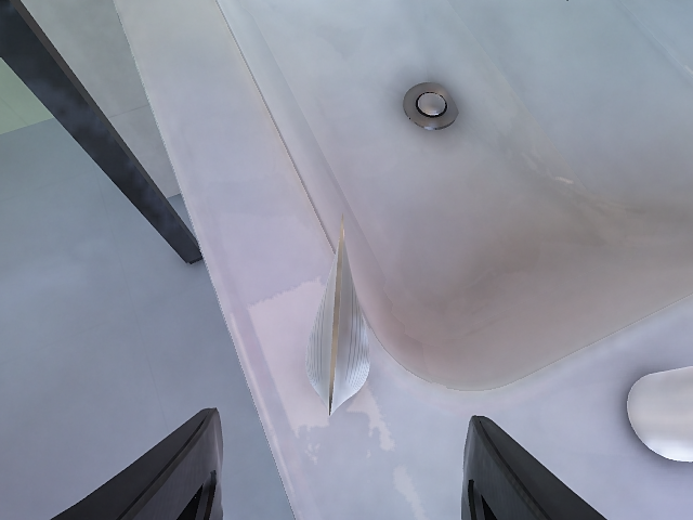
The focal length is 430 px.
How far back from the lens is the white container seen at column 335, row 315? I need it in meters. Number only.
0.109
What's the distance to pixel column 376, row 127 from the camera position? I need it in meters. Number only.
0.442
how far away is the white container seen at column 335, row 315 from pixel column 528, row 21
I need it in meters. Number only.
0.427
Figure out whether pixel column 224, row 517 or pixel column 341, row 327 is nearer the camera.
pixel column 341, row 327
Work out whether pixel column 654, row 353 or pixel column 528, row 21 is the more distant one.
pixel column 528, row 21
